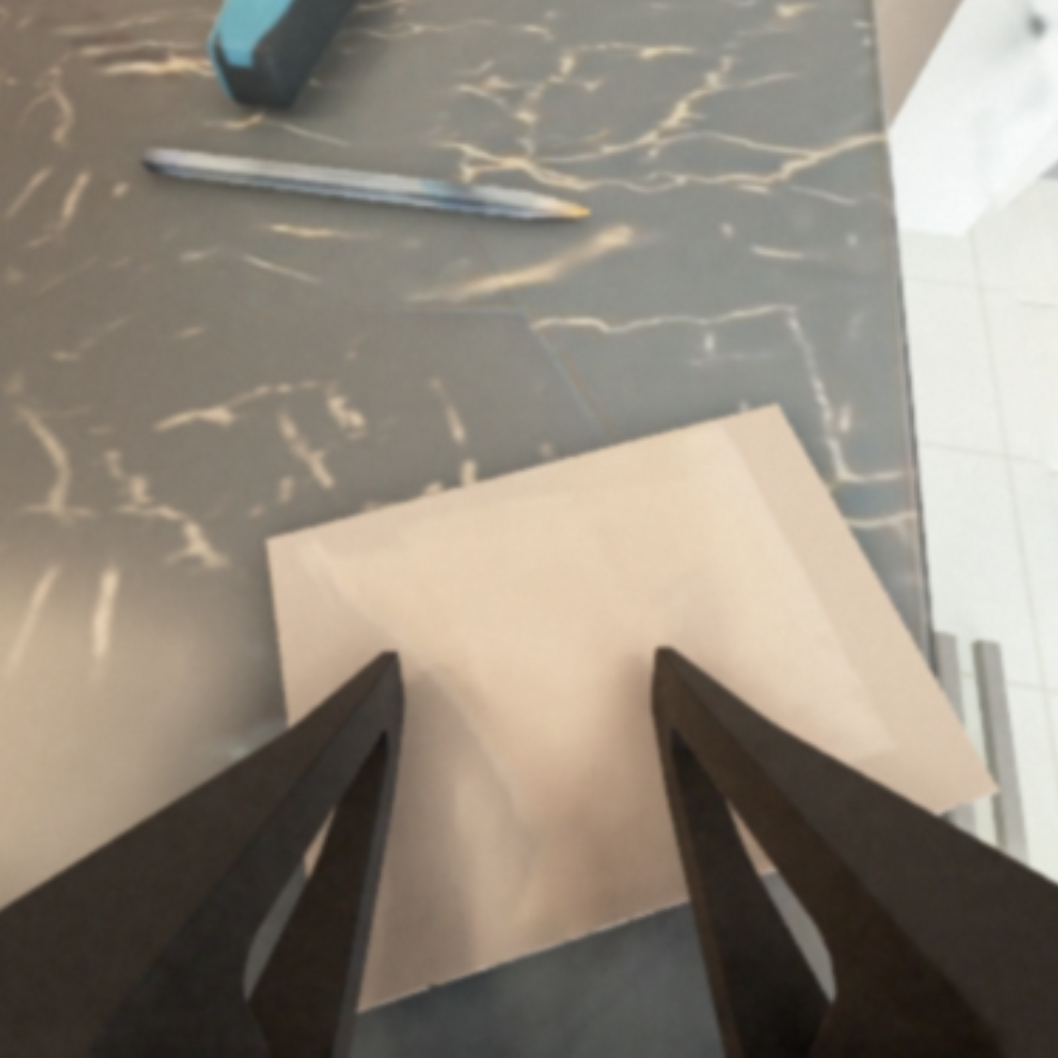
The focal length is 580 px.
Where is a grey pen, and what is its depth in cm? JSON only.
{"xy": [520, 207], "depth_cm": 17.4}
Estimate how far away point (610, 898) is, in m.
0.102
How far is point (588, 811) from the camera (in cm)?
10.8
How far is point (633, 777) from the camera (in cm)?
11.0
